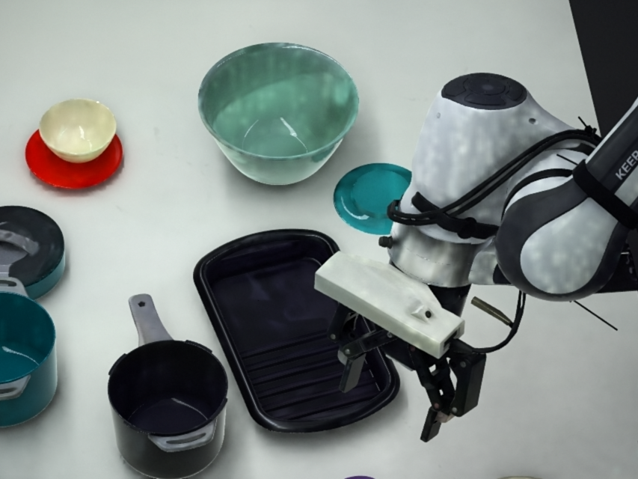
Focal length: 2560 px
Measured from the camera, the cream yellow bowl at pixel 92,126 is 2.73 m away.
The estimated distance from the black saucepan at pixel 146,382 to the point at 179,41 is 0.50 m.
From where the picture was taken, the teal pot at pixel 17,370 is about 2.53 m away.
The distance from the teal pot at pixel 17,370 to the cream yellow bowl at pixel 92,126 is 0.33 m.
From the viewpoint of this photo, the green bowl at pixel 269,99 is 2.74 m away.
